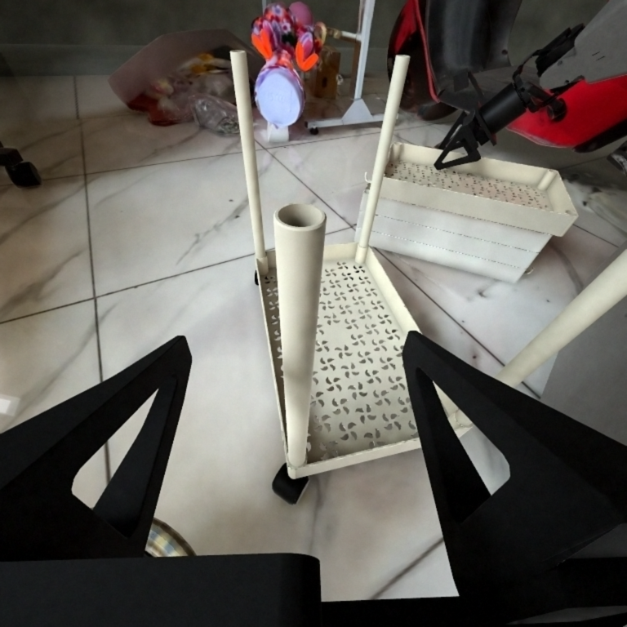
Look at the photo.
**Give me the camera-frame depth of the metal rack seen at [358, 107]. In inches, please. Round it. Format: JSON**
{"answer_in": 41}

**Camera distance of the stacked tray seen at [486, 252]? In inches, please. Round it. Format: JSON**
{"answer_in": 21}

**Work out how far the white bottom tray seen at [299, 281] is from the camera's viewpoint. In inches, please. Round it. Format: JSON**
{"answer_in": 4}

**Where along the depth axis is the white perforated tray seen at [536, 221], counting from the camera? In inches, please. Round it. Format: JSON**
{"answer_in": 18}

